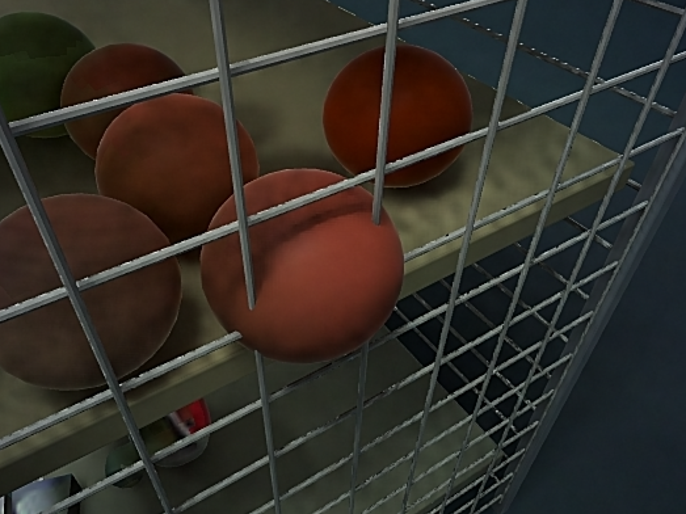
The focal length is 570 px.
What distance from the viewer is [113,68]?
0.936 ft

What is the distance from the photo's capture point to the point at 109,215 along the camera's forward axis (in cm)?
19.6

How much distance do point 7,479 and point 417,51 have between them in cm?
26.1

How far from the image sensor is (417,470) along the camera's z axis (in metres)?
0.569

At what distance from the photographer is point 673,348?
0.811 metres

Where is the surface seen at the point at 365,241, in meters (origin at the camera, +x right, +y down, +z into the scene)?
(0.007, -0.005, 0.195)

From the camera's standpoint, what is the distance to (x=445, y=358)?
1.034ft

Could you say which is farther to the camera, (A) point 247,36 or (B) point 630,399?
(B) point 630,399

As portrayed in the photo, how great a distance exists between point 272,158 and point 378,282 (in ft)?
0.569

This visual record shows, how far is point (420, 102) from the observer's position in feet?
0.897

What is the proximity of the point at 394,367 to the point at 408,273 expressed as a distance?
0.402 metres

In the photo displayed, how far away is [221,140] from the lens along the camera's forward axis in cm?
24.6

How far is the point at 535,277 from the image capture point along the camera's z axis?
906mm

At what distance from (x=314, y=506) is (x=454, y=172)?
1.189 feet

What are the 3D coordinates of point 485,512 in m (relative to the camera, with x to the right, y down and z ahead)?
(0.156, 0.281, 0.631)

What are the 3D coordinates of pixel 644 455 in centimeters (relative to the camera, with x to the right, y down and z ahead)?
(35.3, 23.4, 69.0)

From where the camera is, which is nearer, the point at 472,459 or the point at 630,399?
the point at 472,459

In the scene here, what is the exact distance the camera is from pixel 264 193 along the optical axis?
0.656 feet

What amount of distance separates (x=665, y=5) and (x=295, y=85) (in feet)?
0.751

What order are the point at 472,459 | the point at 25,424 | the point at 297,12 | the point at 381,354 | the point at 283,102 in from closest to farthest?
the point at 25,424 → the point at 283,102 → the point at 297,12 → the point at 472,459 → the point at 381,354

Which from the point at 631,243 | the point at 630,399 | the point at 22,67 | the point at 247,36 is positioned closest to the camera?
the point at 22,67

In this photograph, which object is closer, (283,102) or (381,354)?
(283,102)

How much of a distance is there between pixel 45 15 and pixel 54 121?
26.5cm
